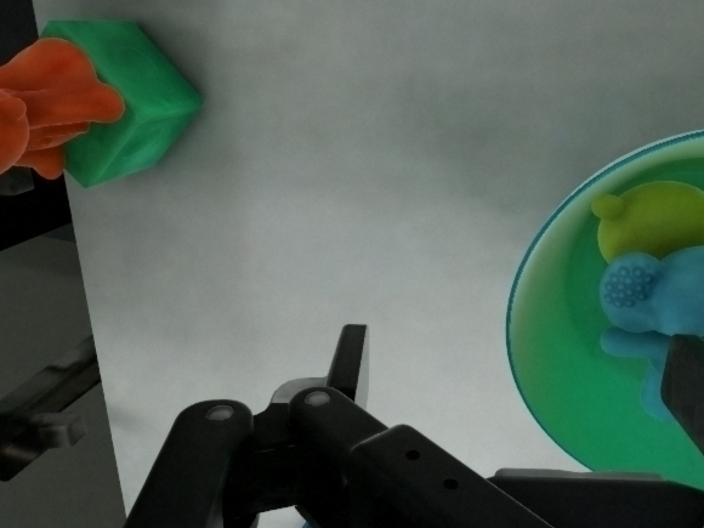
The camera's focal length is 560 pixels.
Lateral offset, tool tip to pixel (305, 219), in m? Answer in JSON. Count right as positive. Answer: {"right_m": -0.090}
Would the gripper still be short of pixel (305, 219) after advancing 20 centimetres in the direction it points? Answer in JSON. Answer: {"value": false}
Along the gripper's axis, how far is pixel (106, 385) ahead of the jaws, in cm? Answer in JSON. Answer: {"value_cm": 20.2}
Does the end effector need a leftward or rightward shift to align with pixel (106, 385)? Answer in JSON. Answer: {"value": "left"}
